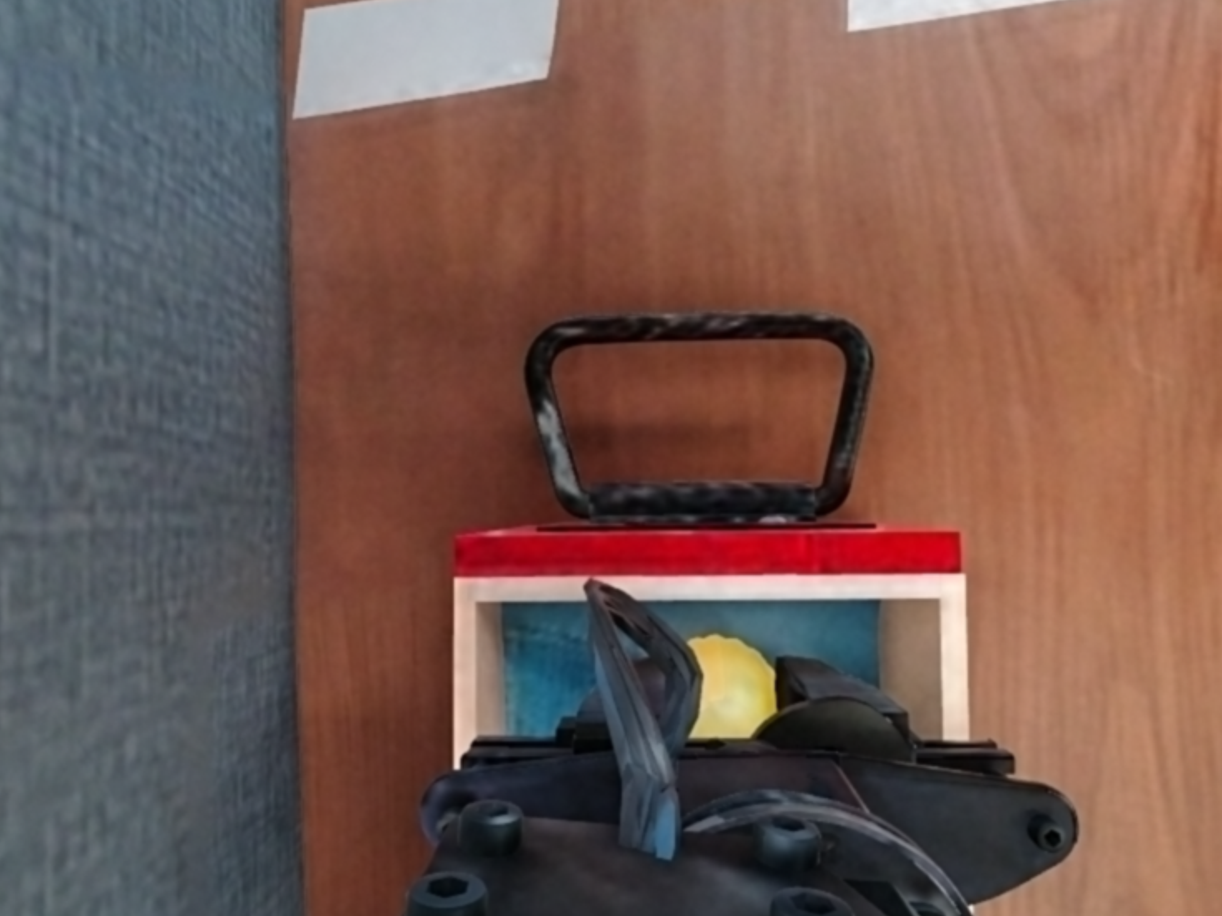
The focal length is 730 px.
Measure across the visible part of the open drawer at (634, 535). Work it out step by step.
Actual size ≈ 10.1 cm
Endpoints: (454, 546), (872, 522)
Apparent size = √((872 − 454)² + (546 − 522)²) = 419 px
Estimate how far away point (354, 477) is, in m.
0.244
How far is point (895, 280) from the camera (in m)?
0.243
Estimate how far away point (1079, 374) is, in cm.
24.1
